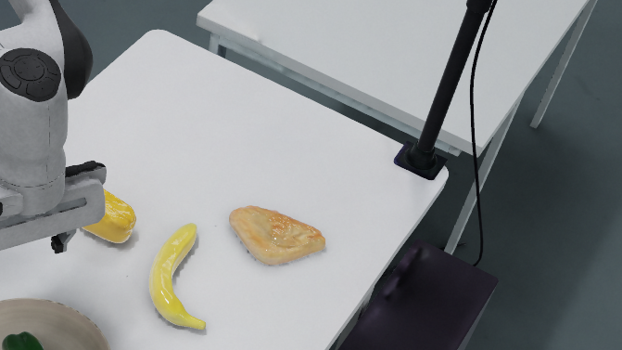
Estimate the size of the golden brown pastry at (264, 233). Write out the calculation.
Real size ≈ 13.4 cm
Endpoints: (229, 218), (309, 254)
Size in the image = √((309 - 229)² + (254 - 218)²) = 88 px
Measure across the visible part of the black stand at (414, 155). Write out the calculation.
Real size ≈ 7.7 cm
Endpoints: (400, 148), (442, 168)
Size in the image = √((442 - 400)² + (168 - 148)²) = 47 px
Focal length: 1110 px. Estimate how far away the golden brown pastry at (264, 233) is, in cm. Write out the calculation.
Depth = focal length × real size / size in the image = 1110 × 13.4 / 88 = 169.0 cm
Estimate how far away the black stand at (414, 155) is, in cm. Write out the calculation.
Depth = focal length × real size / size in the image = 1110 × 7.7 / 47 = 181.9 cm
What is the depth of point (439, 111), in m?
1.768
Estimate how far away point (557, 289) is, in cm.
282.6
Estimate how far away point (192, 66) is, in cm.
196.7
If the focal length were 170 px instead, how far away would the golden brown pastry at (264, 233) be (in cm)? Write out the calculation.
Depth = focal length × real size / size in the image = 170 × 13.4 / 88 = 25.9 cm
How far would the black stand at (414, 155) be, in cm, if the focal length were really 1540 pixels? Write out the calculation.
Depth = focal length × real size / size in the image = 1540 × 7.7 / 47 = 252.3 cm
